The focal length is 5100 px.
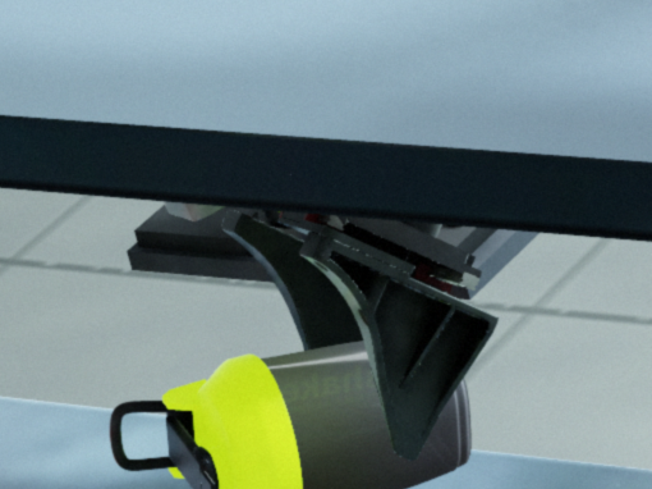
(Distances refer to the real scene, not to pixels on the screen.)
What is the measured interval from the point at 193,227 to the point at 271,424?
0.42 metres

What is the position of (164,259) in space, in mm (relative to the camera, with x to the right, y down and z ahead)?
(-89, 8, 2813)

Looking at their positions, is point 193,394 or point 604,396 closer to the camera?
point 193,394

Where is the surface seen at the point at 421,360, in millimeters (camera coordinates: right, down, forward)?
(45, 55, 2416)

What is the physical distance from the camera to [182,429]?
243.8 centimetres

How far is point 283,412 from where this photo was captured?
2405mm

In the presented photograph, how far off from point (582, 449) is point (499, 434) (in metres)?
0.09

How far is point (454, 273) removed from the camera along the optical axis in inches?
96.04

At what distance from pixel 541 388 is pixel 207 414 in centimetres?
202.7

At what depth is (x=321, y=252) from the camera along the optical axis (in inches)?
93.56

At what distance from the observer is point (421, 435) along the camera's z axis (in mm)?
2429

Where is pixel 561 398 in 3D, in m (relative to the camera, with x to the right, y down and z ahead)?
(0.204, 0.133, 4.419)

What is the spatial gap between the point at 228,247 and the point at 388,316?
38.7cm

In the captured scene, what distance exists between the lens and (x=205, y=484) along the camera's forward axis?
2.41 m

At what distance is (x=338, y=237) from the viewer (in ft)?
7.80

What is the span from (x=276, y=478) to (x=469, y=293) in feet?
1.06

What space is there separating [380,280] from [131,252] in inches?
17.69

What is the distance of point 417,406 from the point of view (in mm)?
2426

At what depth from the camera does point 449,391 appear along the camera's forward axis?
2.42 m

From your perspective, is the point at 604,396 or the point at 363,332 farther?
the point at 604,396
